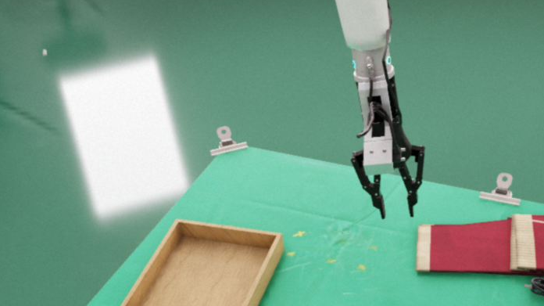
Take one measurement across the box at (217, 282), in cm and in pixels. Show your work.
True size ≈ 21.1 cm
Edges: (143, 270), (264, 290)
Size in the image = √((264 - 143)² + (290 - 270)²) = 123 px
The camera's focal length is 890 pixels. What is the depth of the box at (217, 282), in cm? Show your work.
Depth = focal length × true size / size in the image = 890 × 21.1 / 123 = 152.7 cm
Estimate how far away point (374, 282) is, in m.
1.524
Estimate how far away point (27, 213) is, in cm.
282.8
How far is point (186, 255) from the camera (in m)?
1.592
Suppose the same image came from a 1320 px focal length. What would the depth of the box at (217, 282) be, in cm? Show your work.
Depth = focal length × true size / size in the image = 1320 × 21.1 / 123 = 226.4 cm
